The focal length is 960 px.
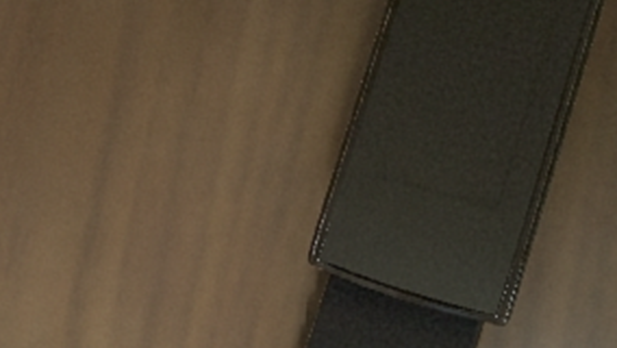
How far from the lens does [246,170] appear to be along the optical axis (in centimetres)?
22.0

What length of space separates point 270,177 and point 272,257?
0.018m

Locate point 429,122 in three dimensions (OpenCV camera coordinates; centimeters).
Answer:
(2.2, -0.9, 18.0)

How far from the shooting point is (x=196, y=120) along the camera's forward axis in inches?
8.79

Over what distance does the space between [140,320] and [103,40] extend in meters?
0.068

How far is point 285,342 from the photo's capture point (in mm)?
213

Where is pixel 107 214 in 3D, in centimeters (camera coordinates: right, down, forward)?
(-4.7, 0.9, 22.3)

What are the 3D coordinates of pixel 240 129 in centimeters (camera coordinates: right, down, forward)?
(-1.6, -1.0, 22.2)

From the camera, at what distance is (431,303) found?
17.7 centimetres

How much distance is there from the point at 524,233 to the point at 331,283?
0.039 metres

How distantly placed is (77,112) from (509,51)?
10.3cm

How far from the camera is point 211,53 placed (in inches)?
8.86

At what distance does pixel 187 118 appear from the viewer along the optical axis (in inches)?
8.80

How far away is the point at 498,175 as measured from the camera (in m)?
0.177

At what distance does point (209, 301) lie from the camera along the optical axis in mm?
217

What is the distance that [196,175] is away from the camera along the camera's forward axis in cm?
22.1
